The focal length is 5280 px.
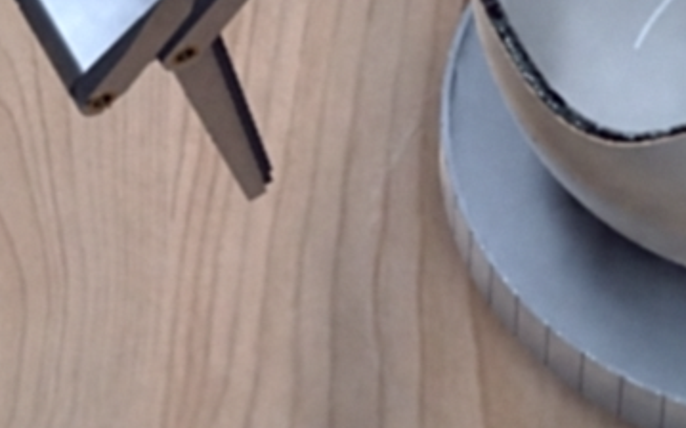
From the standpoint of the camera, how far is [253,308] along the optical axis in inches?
45.44

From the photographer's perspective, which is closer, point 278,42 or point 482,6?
point 482,6

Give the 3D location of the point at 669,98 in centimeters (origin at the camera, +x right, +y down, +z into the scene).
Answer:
(7.2, -2.5, 116.3)

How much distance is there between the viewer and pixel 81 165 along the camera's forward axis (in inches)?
46.39

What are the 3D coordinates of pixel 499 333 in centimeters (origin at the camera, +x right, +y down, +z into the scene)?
(3.4, 2.6, 115.0)

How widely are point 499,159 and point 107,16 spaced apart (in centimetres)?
16.2

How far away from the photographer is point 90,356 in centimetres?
114.6

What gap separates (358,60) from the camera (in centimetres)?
119.6

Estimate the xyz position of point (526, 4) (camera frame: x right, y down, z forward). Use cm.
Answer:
(4.0, -4.6, 116.2)

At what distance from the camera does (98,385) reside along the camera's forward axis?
1142 mm

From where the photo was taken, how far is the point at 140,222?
116.9cm

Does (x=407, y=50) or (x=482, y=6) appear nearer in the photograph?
(x=482, y=6)

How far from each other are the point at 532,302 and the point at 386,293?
38 millimetres

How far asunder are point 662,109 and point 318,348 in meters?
0.093

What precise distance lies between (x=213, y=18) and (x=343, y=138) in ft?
0.555

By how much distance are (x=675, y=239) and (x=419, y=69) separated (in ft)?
0.370

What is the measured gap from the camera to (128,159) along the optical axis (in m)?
1.179

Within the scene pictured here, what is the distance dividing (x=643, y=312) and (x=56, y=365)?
0.127 meters

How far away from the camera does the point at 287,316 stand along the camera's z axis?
3.783 feet

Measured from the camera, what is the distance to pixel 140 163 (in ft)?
3.867
